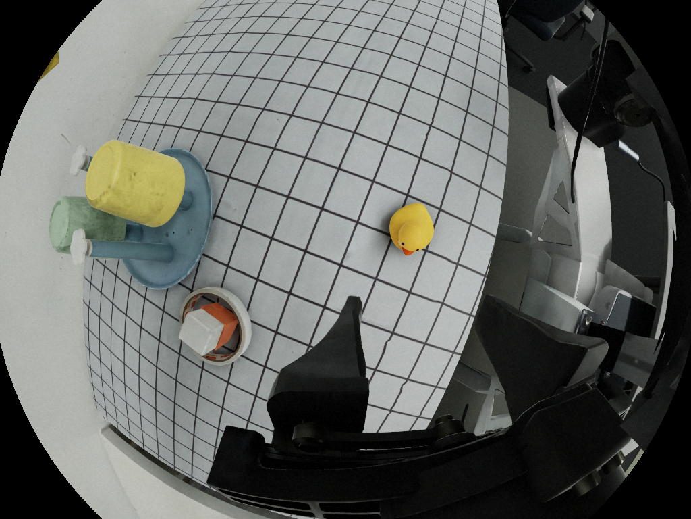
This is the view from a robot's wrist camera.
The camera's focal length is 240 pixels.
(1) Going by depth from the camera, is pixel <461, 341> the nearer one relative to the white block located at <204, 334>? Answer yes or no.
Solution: no
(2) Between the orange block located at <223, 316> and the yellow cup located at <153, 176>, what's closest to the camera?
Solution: the yellow cup
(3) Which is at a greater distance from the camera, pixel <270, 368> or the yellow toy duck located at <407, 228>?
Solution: pixel <270, 368>
